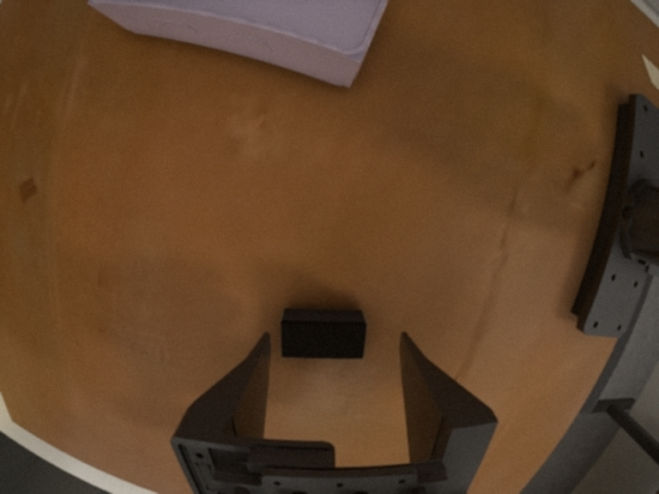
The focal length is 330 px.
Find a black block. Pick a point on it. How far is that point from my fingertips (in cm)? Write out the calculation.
Where the fingertips would meet: at (335, 341), depth ≈ 17.8 cm
Black block: at (308, 342), depth ≈ 18.6 cm
Ahead = object depth − fingertip depth = 18.6 − 17.8 = 0.8 cm
Right of the fingertips ≈ -1.6 cm
Down from the fingertips ≈ 0.3 cm
Total distance = √(ahead² + right² + down²) = √(0.8² + (-1.6)² + 0.3²) = 1.8 cm
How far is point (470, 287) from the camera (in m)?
0.205
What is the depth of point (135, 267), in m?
0.191
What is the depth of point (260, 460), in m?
0.091
